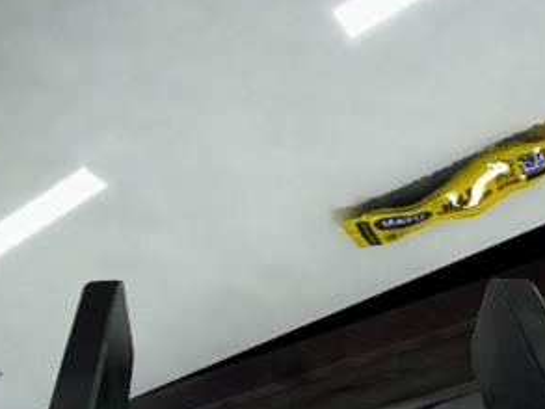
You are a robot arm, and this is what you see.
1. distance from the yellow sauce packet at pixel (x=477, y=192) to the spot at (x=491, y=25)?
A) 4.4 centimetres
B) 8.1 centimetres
B)
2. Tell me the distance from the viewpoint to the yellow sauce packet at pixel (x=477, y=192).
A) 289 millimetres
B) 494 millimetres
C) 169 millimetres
A)
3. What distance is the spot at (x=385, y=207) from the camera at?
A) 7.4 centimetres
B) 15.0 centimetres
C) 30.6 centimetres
C)
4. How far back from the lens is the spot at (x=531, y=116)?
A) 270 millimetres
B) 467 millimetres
A)
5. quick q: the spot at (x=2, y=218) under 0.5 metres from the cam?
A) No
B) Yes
B)
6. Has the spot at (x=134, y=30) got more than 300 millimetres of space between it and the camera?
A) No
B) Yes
A)
